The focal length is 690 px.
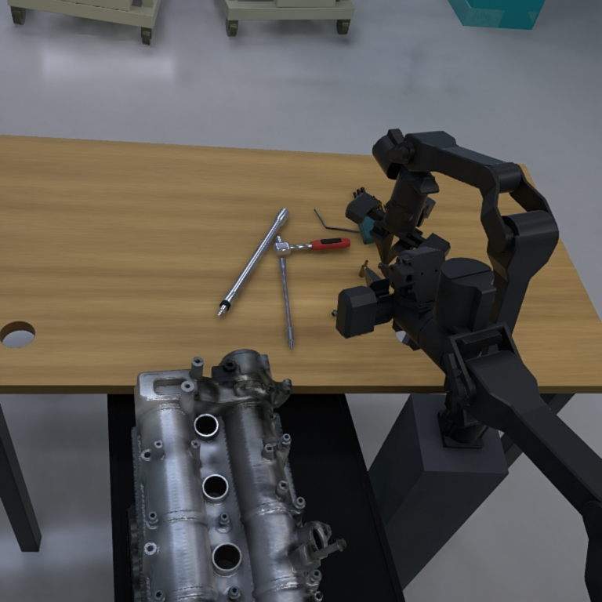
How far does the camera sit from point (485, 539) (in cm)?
182.3

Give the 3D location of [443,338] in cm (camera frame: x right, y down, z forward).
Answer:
(16.0, 4.2, 77.4)

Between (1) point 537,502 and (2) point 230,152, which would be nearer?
(2) point 230,152

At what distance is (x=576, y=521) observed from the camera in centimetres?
190.2

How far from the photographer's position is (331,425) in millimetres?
1231

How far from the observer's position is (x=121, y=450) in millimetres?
1133

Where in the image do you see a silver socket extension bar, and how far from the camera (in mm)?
[282,263], 1267 mm

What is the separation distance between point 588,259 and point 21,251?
6.933 ft

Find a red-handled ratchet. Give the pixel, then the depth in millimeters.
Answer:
(329,244), 1312 millimeters

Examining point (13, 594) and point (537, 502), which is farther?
point (537, 502)

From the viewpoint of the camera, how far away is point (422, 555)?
4.472ft

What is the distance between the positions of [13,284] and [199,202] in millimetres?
382

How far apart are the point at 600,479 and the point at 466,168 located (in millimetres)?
480

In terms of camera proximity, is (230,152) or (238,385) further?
(230,152)

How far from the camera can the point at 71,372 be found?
3.493ft

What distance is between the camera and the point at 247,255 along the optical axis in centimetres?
128.4

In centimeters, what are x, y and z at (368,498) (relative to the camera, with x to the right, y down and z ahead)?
(11.2, 32.7, 114.1)

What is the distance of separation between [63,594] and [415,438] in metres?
0.962

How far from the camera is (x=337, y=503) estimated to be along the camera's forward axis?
44.63 inches
